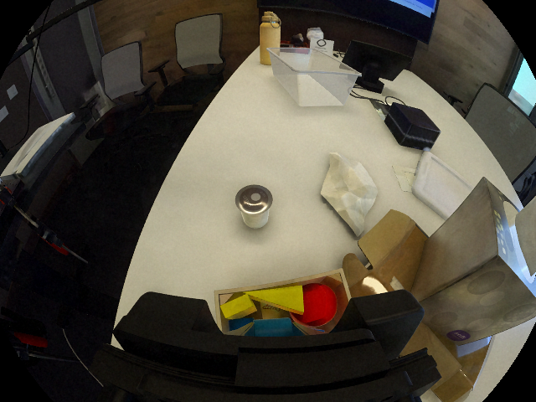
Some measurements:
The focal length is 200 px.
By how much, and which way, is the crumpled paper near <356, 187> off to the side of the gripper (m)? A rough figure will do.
Right: 0.14m.
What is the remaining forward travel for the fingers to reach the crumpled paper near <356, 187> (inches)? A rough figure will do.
8in.
